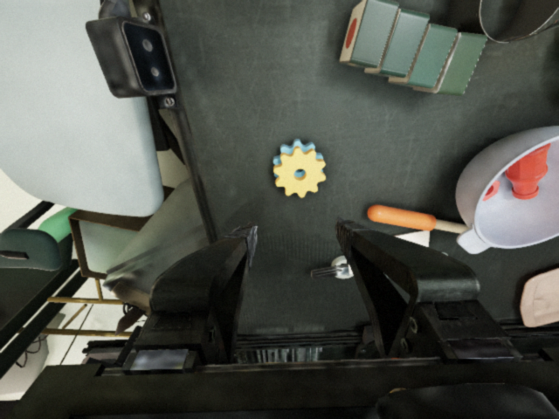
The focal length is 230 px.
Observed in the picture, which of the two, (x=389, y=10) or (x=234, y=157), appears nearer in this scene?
(x=389, y=10)

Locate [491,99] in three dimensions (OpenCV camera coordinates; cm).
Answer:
(19.8, -10.3, 21.2)

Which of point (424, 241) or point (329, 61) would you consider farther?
point (424, 241)

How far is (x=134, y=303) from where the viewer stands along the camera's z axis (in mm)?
598

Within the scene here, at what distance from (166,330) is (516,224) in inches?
13.93

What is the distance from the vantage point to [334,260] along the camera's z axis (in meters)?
0.315

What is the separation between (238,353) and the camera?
17.47 inches

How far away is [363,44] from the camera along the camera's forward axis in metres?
0.157

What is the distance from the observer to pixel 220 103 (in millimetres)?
210

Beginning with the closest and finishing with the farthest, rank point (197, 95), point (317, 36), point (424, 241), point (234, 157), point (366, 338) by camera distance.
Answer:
point (317, 36), point (197, 95), point (234, 157), point (424, 241), point (366, 338)

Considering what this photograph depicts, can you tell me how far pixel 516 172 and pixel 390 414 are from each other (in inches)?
11.41

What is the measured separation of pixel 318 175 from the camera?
22.9 centimetres

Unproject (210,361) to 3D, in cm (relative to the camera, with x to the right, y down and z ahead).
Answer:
(-2.2, 4.9, 7.3)

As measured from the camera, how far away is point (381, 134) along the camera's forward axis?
22.7 centimetres

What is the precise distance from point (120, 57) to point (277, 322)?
399 mm

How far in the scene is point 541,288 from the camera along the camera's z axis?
1.157 ft

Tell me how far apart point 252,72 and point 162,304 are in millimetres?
196
